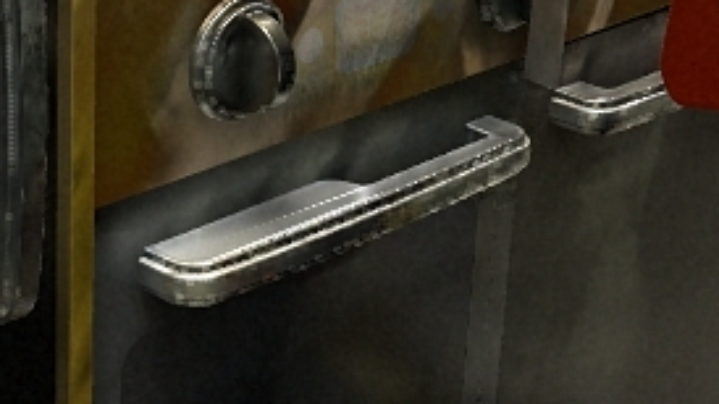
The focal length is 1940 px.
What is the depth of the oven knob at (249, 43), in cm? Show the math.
True size ≈ 4.6 cm
Edges: (249, 2), (249, 112)
Size in the image = 112 − 2 = 110 px
Depth = focal length × true size ÷ size in the image = 1940 × 4.6 ÷ 110 = 81.1 cm
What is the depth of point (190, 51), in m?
0.790
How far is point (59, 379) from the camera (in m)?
0.787
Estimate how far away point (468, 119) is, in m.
0.969
